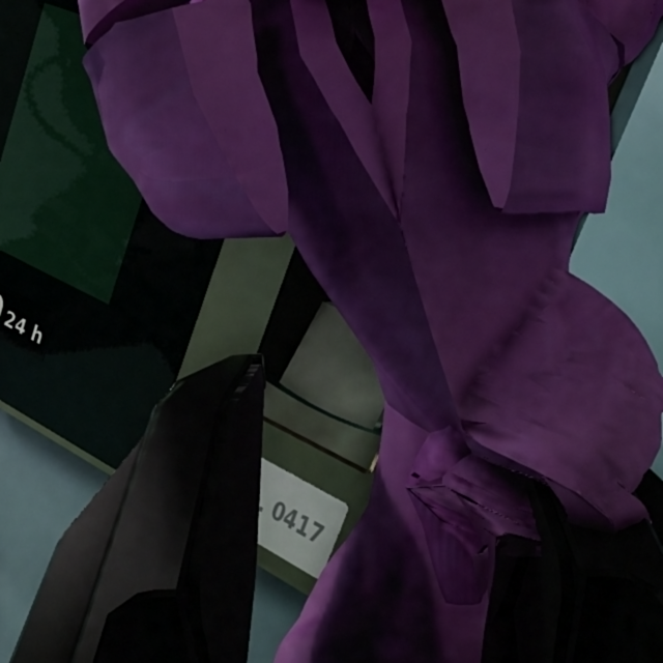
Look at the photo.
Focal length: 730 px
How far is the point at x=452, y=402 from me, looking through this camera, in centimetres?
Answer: About 6.4 cm.
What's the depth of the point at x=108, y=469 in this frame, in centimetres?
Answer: About 16.2 cm.
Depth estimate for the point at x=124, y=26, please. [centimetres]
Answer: About 6.3 cm.
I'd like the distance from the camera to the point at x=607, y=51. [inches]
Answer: About 3.0 in.
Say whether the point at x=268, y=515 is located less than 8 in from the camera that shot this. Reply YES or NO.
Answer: YES.
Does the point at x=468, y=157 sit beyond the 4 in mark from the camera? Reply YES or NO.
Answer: NO.
